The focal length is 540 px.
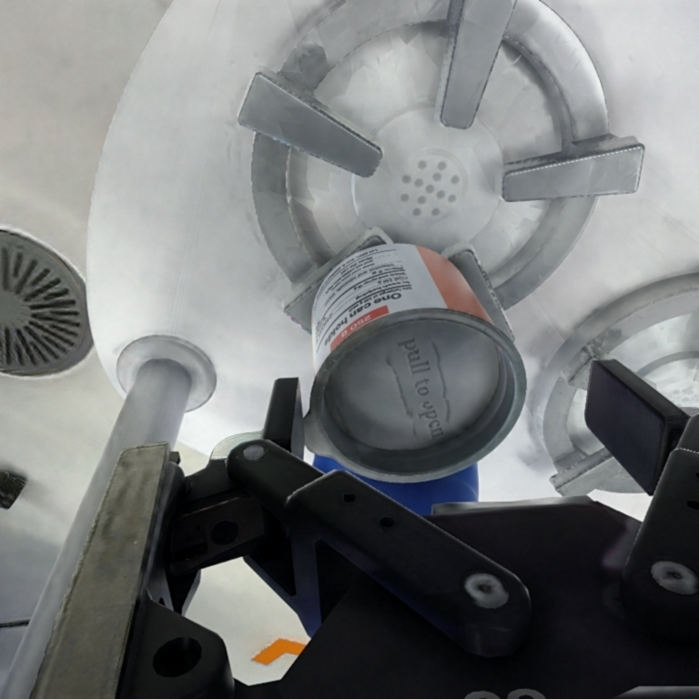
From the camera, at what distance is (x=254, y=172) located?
19.2 cm

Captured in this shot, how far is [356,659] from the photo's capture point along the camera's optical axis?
7.1 centimetres

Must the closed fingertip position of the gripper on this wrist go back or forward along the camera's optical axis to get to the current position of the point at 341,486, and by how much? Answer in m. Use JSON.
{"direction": "back", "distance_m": 0.078}

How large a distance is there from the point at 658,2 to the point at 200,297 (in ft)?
0.648

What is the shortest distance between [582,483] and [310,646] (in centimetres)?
23.5

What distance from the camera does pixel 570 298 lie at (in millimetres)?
241

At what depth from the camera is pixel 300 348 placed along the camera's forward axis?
248 millimetres

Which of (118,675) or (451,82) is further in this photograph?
(451,82)

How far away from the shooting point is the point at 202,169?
20.2 cm

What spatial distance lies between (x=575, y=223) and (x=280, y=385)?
5.35 inches

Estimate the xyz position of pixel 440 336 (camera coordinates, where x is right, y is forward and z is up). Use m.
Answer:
(0.028, 0.166, 0.004)

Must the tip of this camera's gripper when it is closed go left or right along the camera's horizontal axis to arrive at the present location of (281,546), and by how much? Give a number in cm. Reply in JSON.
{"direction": "left", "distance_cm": 4.3}

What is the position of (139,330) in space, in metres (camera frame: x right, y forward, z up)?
(-0.093, 0.239, 0.008)

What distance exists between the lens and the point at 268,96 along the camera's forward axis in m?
0.165

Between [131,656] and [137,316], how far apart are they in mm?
186

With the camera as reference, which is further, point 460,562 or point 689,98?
point 689,98

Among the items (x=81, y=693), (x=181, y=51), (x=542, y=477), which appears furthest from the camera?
(x=542, y=477)

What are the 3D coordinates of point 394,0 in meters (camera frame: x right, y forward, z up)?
(0.014, 0.165, 0.107)

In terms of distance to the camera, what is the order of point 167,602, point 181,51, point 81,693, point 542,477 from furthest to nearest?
point 542,477 > point 181,51 > point 167,602 > point 81,693

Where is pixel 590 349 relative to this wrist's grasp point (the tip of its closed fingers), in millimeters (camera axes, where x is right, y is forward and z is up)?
(76, 59, 10)

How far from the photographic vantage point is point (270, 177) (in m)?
0.193

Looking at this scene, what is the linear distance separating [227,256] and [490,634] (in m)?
0.184

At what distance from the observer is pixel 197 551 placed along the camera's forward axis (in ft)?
0.361

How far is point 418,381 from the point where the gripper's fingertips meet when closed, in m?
0.005

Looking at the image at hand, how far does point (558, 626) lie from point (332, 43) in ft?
0.557

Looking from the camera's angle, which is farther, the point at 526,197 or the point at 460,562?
the point at 526,197

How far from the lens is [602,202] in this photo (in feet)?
0.712
